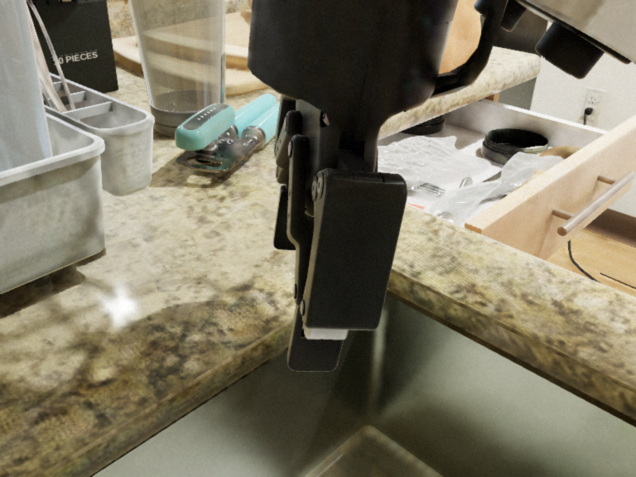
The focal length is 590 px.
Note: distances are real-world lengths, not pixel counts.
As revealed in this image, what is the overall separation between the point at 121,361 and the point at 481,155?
2.317ft

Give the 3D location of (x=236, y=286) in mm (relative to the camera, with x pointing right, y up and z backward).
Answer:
(-52, -30, -374)

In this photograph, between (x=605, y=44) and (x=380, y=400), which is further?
(x=380, y=400)

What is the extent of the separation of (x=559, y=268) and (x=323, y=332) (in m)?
0.234

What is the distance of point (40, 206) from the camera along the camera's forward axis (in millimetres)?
322

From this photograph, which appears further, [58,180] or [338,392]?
[338,392]

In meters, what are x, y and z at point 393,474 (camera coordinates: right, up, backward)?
(0.056, -0.175, -0.437)

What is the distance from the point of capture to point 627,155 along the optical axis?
0.797 metres

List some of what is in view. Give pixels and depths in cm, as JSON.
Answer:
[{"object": "teal kitchen utensil", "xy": [222, 125], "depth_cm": 52.1}]

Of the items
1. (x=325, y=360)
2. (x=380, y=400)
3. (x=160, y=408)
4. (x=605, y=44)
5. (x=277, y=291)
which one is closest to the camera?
(x=605, y=44)

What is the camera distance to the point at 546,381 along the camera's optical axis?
33.3cm

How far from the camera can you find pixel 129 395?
0.957ft

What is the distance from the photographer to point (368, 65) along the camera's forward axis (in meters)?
0.197

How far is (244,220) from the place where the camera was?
0.448m

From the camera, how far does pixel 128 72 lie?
79.9 cm

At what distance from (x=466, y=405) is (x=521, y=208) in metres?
0.262

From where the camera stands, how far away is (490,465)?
390 mm

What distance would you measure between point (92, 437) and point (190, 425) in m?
0.056
